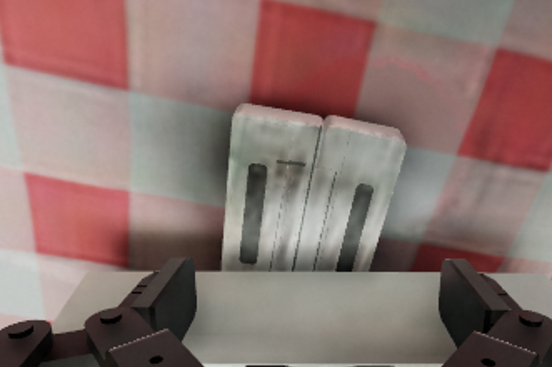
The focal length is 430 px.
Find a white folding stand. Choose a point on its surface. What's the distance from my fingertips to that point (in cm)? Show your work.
Where the fingertips would meet: at (316, 277), depth ≈ 15.5 cm
White folding stand: at (326, 189), depth ≈ 15.8 cm
Forward = object depth - fingertip depth = 15.8 - 15.5 = 0.3 cm
Right of the fingertips ≈ 0.3 cm
Down from the fingertips ≈ -3.2 cm
Distance = sqrt(forward^2 + right^2 + down^2) = sqrt(0.3^2 + 0.3^2 + (-3.2)^2) = 3.2 cm
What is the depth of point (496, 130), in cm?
16.0
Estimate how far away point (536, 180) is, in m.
0.170
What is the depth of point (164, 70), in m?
0.151
